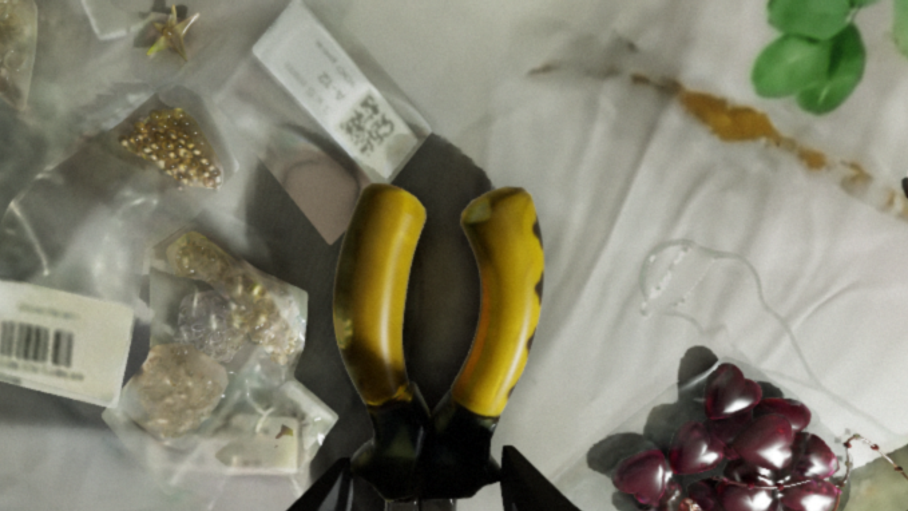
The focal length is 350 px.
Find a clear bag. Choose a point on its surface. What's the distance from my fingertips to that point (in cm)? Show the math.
Where the fingertips would meet: pixel (427, 468), depth ≈ 10.4 cm
Clear bag: pixel (332, 96), depth ≈ 9.6 cm
Forward = object depth - fingertip depth = 9.6 - 10.4 = -0.8 cm
Right of the fingertips ≈ -2.6 cm
Down from the fingertips ≈ -10.6 cm
Straight-line distance = √(forward² + right² + down²) = √((-0.8)² + (-2.6)² + (-10.6)²) = 10.9 cm
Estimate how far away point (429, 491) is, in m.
0.100
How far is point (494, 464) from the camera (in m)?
0.104
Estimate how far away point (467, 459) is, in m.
0.099
